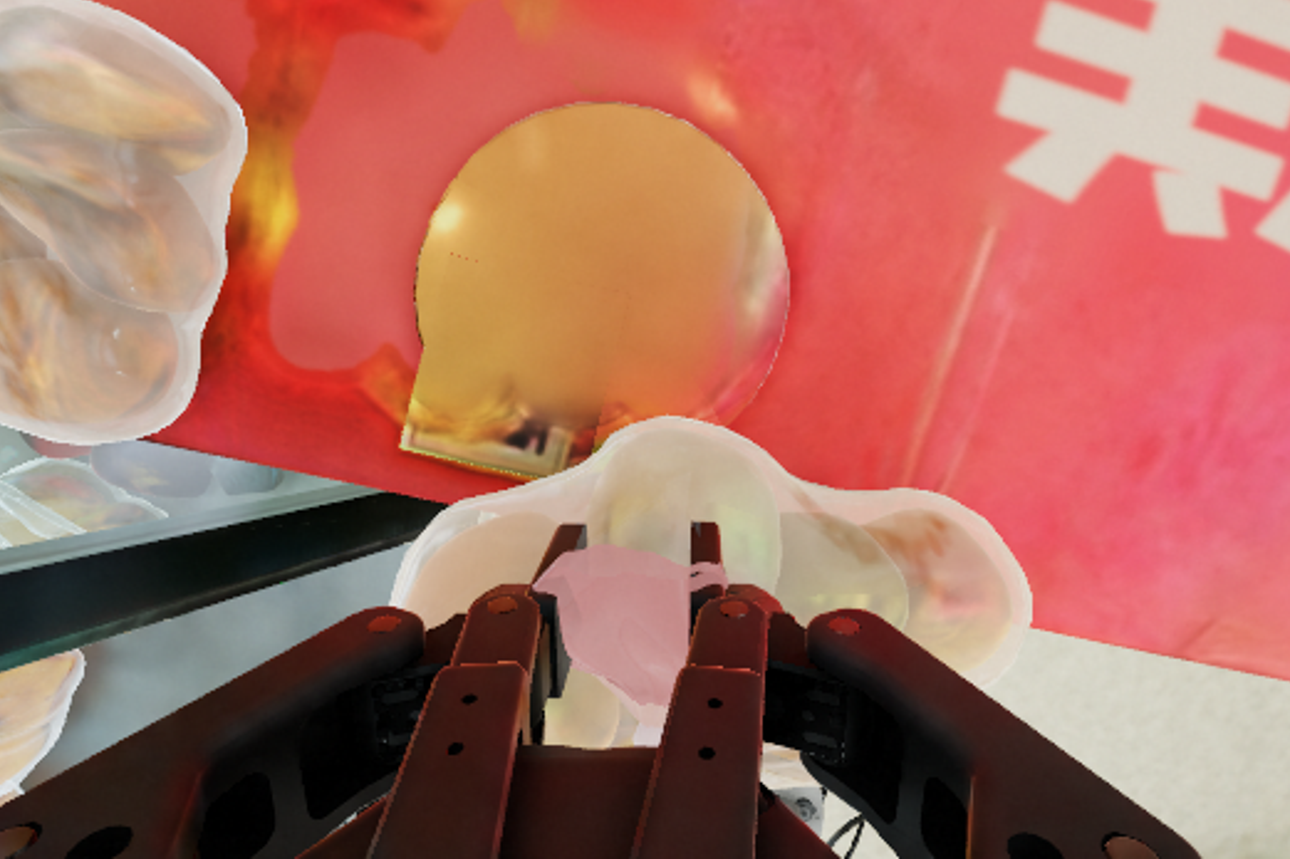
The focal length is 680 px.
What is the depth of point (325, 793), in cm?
10.7
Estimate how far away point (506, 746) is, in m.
0.082
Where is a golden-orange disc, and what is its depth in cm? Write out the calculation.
Position in the image: (560, 305)
Endpoints: (416, 277), (789, 306)
Size in the image = √((789 - 416)² + (306 - 277)²) = 374 px
True size ≈ 16.0 cm
Distance from the camera = focal length · true size / size in the image = 680 · 16.0 / 374 = 29.1 cm
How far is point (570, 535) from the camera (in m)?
0.153
